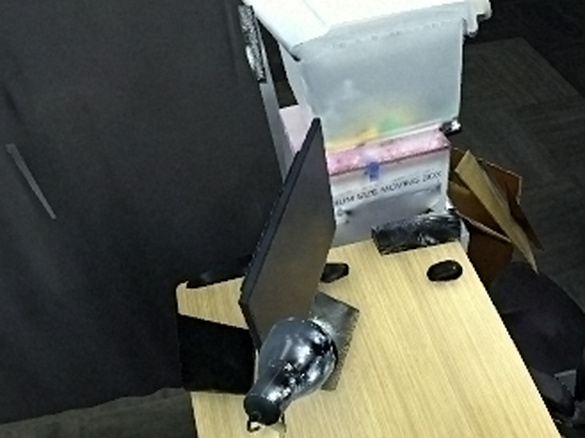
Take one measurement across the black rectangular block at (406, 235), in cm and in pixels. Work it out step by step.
True size ≈ 25.2 cm
Opposite edges: (373, 243), (462, 222)
Size in the image = √((462 - 373)² + (243 - 222)²) = 91 px
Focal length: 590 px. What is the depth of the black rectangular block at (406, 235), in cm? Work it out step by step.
Depth = focal length · true size / size in the image = 590 · 25.2 / 91 = 163.4 cm
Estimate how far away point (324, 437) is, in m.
1.22
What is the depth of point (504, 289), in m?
1.75
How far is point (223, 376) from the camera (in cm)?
131.7
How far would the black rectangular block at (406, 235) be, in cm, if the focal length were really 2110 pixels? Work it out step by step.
Depth = focal length · true size / size in the image = 2110 · 25.2 / 91 = 584.3 cm
